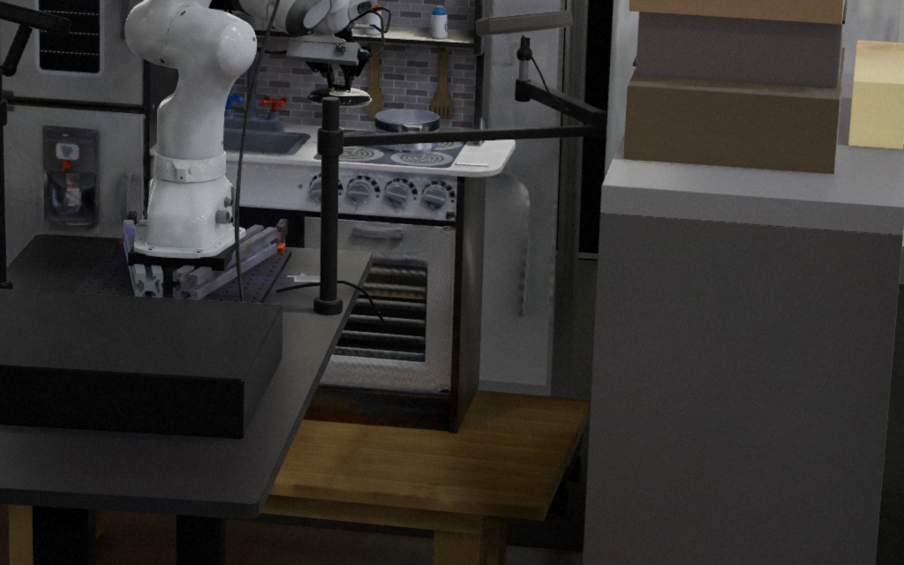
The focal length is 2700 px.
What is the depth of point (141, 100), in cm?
504.6
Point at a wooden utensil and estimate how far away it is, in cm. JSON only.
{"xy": [442, 103], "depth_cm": 523.0}
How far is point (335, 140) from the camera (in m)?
4.298
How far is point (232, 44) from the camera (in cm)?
437.4
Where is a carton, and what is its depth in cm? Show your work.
Pixel: (793, 122)
Edges: (626, 96), (840, 111)
Apparent span = sqrt((840 - 626)^2 + (111 - 96)^2) = 215 px
Real span ≈ 33.2 cm
Distance from the camera = focal length * real span / apparent span = 2700 * 33.2 / 215 = 416.9 cm
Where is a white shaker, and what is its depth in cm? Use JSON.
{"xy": [441, 26], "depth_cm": 508.4}
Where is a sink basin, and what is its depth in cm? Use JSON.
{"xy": [275, 141], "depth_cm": 521.2}
